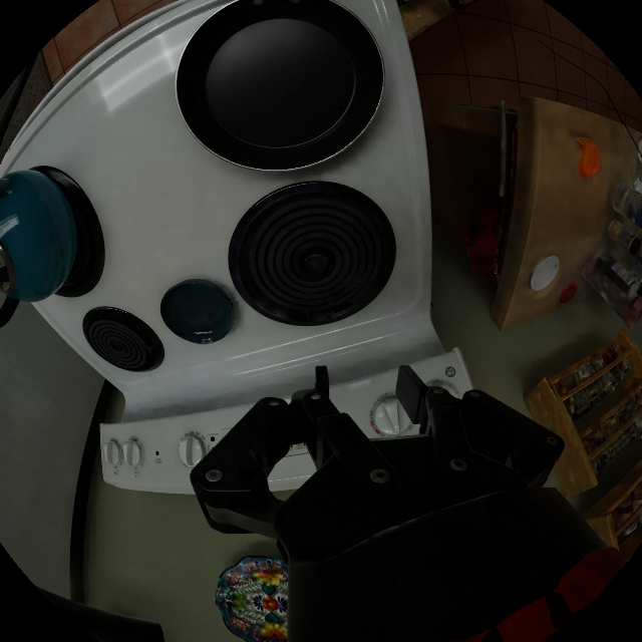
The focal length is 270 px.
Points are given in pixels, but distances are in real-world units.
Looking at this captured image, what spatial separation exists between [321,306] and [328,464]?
0.359 m

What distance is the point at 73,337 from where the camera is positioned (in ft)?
1.337

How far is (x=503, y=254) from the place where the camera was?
0.541 meters

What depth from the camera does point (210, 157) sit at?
0.846 feet

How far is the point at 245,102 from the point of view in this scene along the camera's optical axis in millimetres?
211

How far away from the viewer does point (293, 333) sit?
480 mm

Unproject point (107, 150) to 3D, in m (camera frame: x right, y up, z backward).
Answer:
(-0.268, 0.214, -0.213)

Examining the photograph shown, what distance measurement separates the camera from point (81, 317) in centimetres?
37.8

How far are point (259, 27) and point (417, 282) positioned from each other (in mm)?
431

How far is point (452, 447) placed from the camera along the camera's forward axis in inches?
2.90

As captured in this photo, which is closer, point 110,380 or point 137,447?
point 137,447

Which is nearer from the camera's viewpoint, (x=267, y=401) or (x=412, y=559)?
(x=412, y=559)

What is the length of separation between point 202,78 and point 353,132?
0.176m

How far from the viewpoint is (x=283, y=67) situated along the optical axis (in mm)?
189

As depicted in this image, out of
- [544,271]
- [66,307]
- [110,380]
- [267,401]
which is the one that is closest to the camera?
[267,401]

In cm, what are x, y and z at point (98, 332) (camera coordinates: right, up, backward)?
(-44.5, -2.3, -40.9)
